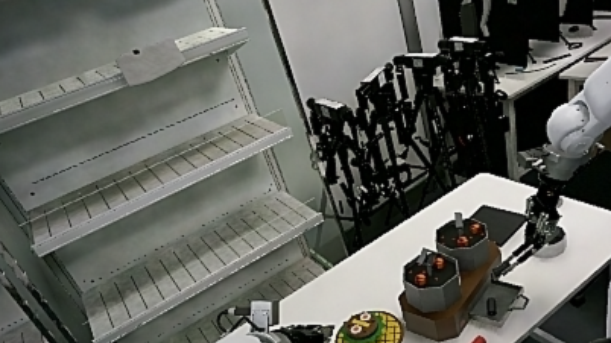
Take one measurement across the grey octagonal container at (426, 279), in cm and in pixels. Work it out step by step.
Real span ≈ 13.5 cm
Opposite edges: (402, 282), (458, 276)
Apparent span = √((458 - 402)² + (282 - 276)²) = 56 px
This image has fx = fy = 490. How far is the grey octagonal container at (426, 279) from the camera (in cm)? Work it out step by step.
Distance from the camera = focal length · real span / apparent span = 490 · 13.5 / 56 = 118.1 cm
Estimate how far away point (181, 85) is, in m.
1.836
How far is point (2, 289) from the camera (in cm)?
170.8
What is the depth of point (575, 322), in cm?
202.8
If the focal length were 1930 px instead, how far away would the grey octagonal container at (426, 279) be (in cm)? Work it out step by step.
Distance from the camera = focal length · real span / apparent span = 1930 · 13.5 / 56 = 465.3 cm
